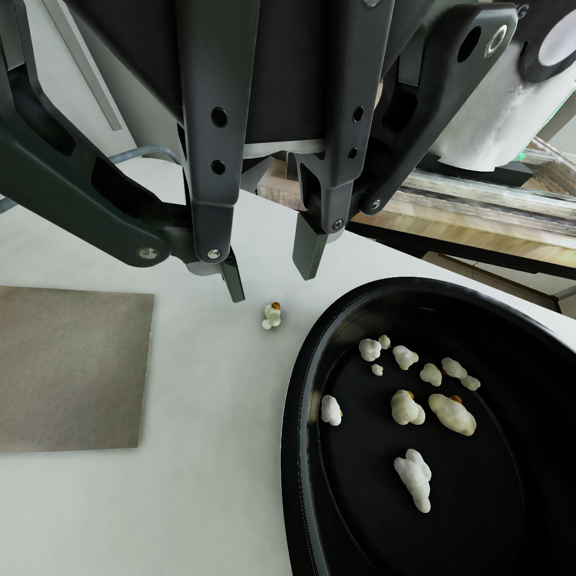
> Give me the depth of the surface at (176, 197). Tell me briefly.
About 24.9 centimeters from the camera.
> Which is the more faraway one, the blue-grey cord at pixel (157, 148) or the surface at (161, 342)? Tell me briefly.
That would be the blue-grey cord at pixel (157, 148).
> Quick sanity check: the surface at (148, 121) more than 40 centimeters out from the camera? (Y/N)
Y
